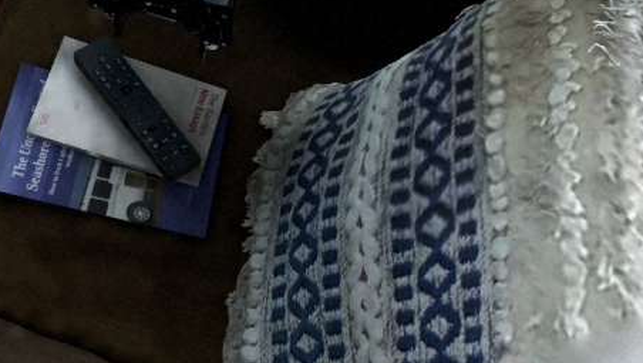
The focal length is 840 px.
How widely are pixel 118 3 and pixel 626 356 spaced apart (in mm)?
596

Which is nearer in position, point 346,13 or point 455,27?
point 455,27

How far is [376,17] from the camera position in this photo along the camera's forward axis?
1.088 meters

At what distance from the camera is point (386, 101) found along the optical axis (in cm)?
79.3

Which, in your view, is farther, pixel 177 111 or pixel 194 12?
pixel 177 111

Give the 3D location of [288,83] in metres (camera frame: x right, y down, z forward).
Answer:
(-0.040, -0.117, 1.013)

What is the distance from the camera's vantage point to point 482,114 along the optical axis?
703 millimetres

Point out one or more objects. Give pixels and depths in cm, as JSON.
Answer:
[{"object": "black remote control", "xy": [174, 148], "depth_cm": 89.7}, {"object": "blue book", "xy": [78, 184], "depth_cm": 87.9}]

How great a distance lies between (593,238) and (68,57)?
592 millimetres

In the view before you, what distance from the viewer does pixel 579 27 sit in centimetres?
70.2

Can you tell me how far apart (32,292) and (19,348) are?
58 millimetres

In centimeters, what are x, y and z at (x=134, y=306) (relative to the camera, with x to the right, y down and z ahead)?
(-19.4, 13.0, 86.6)

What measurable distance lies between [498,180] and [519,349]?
0.138 metres

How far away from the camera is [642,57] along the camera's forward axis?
26.71 inches

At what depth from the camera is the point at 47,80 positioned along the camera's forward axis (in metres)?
0.910

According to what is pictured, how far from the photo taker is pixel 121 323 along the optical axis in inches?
33.80

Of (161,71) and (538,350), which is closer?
(538,350)

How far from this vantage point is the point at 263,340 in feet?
2.572
